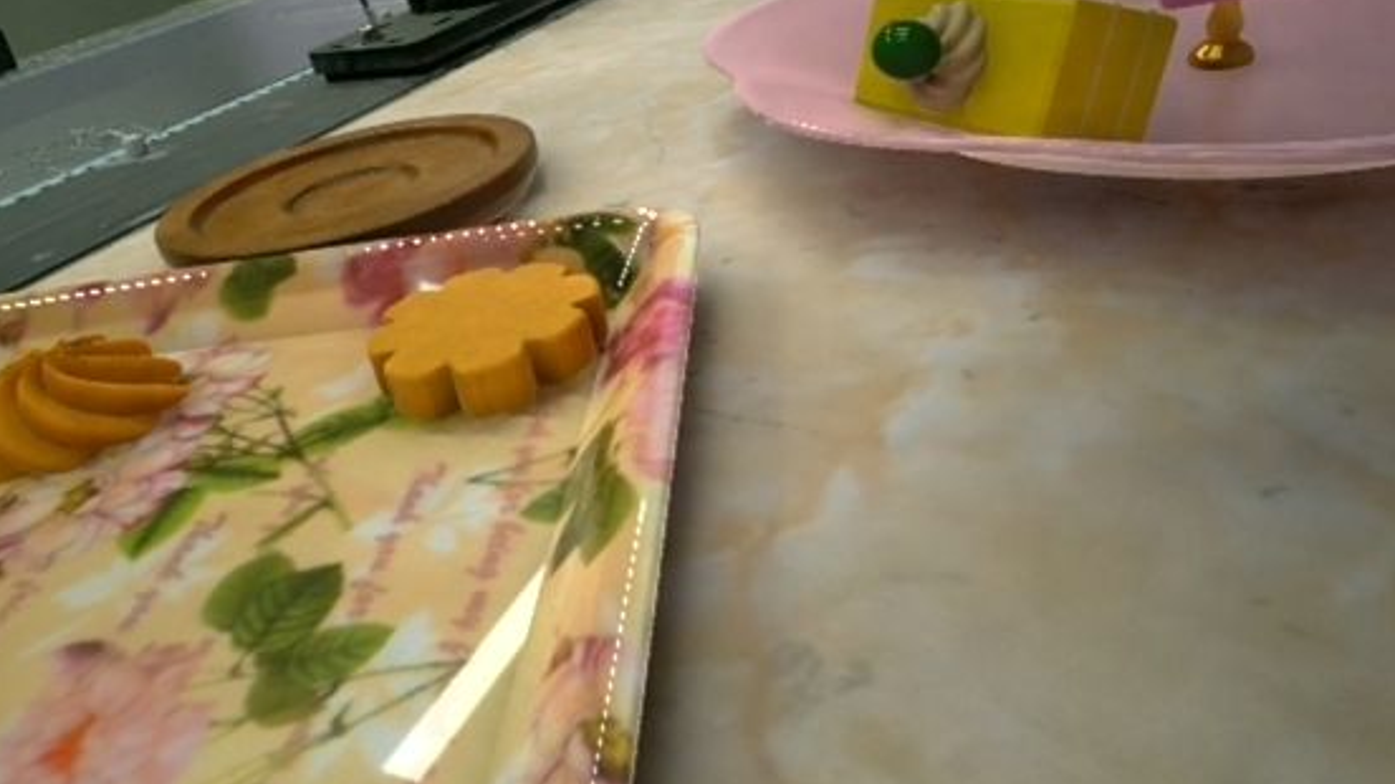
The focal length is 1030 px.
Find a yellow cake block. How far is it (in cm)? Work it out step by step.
Location: (1105, 82)
Endpoints: (861, 52), (1162, 75)
Span in the image = √((1162 − 861)² + (75 − 52)²) = 302 px
Real span ≈ 6.2 cm
Depth = focal length × real span / span in the image = 1030 × 6.2 / 302 = 21.1 cm
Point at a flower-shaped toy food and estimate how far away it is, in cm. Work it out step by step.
Location: (547, 322)
Endpoints: (376, 379), (603, 303)
Span in the image = √((603 − 376)² + (379 − 303)²) = 239 px
Real span ≈ 4.4 cm
Depth = focal length × real span / span in the image = 1030 × 4.4 / 239 = 19.0 cm
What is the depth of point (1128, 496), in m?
0.136
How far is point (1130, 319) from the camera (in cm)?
17.4
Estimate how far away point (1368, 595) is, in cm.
11.5
